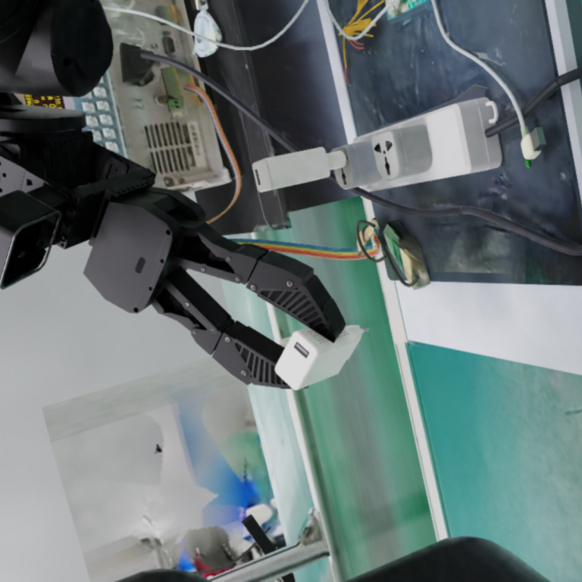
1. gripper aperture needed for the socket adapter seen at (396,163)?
approx. 0.045 m
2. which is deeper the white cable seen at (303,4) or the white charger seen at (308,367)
the white cable
